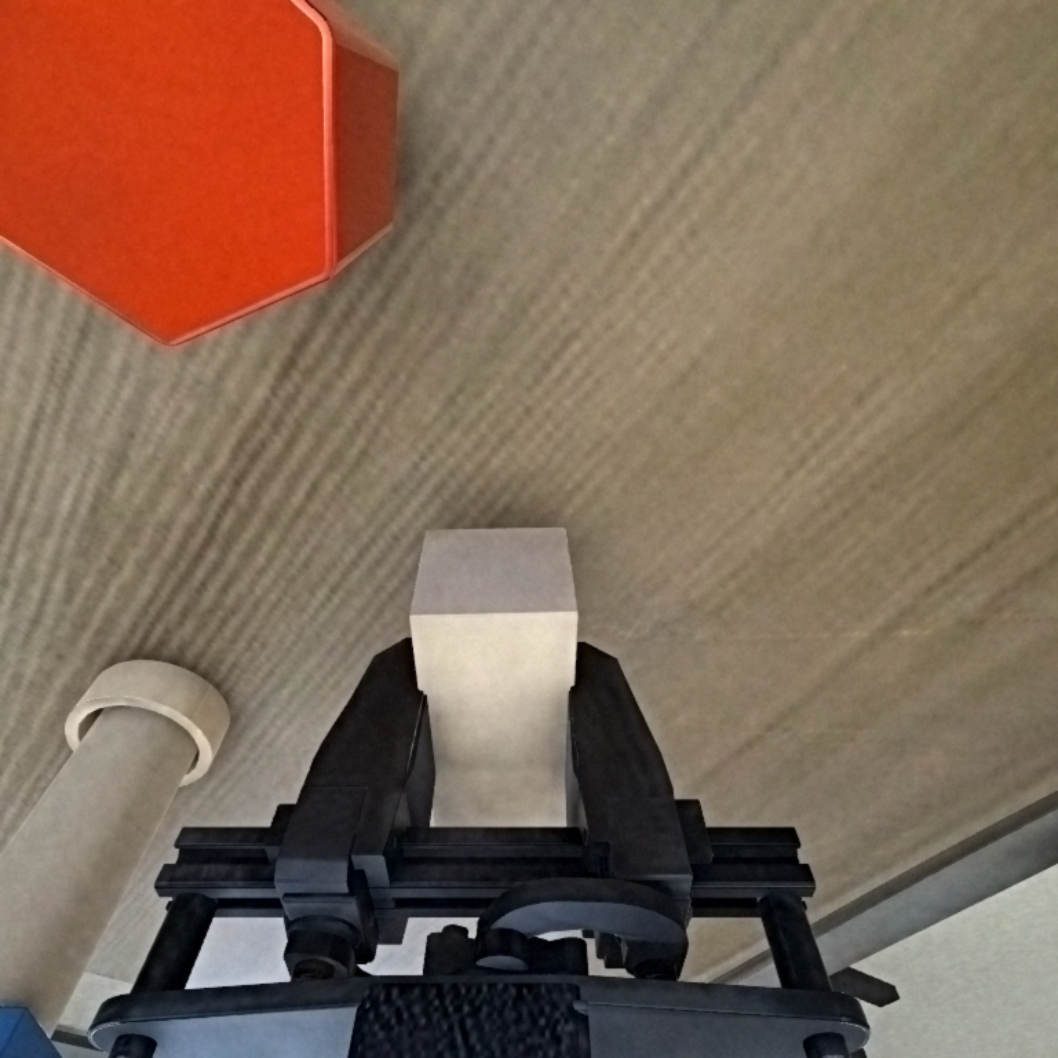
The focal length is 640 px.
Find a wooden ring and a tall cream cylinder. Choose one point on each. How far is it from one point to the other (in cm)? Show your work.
Wooden ring: at (148, 688), depth: about 18.9 cm
Tall cream cylinder: at (152, 752), depth: about 18.1 cm
Difference in the image plane: about 1.7 cm
Depth difference = 18.9 - 18.1 = 0.8 cm
Distance = sqrt(difference in the image plane^2 + depth difference^2) = sqrt(1.7^2 + 0.8^2) = 1.9 cm
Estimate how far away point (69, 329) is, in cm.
14.4
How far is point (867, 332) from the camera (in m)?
0.147
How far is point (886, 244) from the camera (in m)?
0.137
